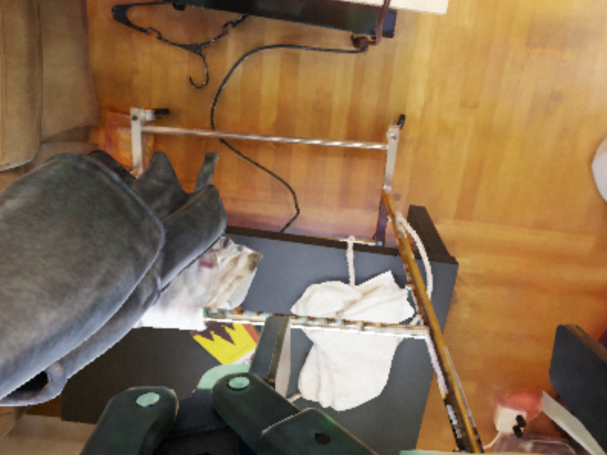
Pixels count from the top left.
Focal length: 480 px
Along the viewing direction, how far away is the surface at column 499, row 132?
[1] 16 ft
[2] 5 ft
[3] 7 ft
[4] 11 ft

2

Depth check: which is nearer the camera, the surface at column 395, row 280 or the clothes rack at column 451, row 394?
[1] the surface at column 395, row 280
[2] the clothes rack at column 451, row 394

2

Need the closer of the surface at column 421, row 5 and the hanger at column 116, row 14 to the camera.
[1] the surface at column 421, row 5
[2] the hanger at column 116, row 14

1

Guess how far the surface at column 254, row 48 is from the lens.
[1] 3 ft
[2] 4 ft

2

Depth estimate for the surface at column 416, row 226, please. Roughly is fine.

4 ft

